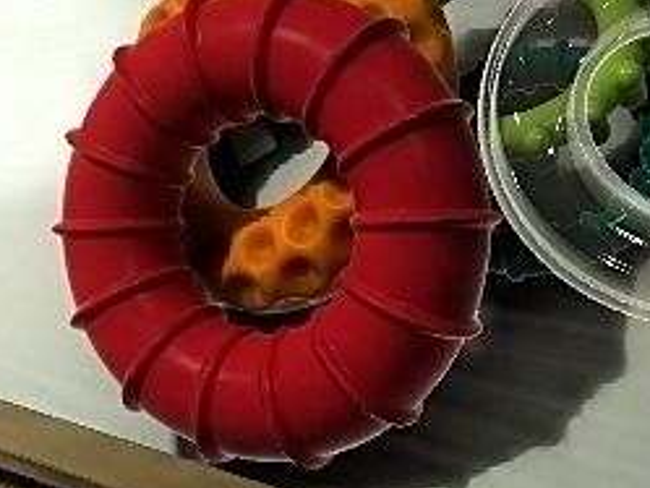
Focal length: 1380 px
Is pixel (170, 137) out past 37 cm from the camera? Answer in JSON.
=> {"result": false}
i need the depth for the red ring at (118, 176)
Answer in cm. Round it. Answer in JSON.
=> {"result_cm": 28}
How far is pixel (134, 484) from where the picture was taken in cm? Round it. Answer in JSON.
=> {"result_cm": 22}
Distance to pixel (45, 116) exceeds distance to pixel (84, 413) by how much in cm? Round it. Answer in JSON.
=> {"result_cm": 7}
